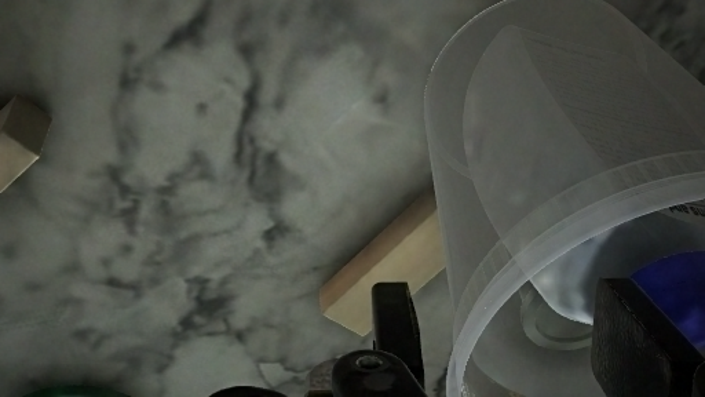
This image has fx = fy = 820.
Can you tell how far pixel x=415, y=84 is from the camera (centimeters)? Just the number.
30.6

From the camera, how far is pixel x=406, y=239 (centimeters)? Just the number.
33.0

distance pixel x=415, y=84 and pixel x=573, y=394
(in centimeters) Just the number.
12.4

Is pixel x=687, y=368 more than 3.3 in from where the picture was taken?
Yes.

